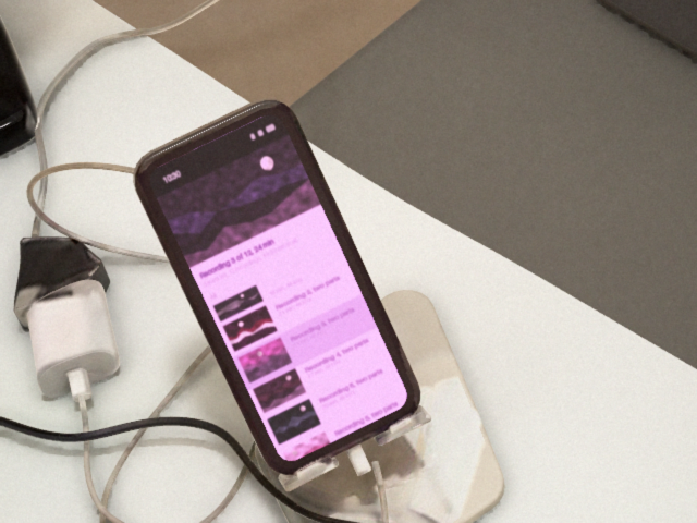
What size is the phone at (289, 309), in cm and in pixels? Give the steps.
Physical size ~ 18.3 cm
Edge pixels: (202, 125), (366, 472)
Apparent size = sqrt((366 - 202)**2 + (472 - 125)**2) = 384 px
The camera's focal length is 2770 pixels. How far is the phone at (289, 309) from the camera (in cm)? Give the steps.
Depth = focal length * physical size / apparent size = 2770 * 18.3 / 384 = 132.0 cm
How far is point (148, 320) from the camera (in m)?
1.434
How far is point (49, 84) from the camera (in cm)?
154.5
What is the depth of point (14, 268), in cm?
147.7
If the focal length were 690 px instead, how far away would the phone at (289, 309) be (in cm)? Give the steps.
Depth = focal length * physical size / apparent size = 690 * 18.3 / 384 = 32.9 cm
